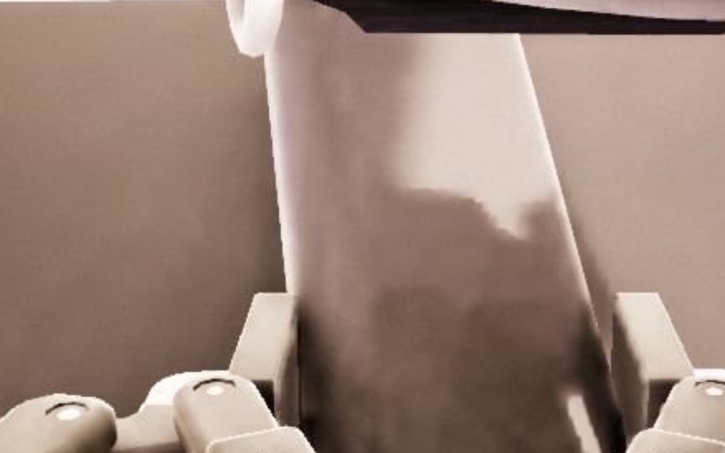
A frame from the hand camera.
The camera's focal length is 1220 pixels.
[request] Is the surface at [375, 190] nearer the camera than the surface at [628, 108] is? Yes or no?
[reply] yes
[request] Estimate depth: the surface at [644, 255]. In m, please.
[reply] 0.259
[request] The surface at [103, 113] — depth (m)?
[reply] 0.271
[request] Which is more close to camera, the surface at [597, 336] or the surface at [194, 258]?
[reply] surface at [597, 336]
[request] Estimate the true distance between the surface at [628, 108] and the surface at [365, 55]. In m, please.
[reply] 0.085
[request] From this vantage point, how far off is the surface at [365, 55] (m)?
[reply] 0.234
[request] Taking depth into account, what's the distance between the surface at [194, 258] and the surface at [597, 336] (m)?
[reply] 0.085
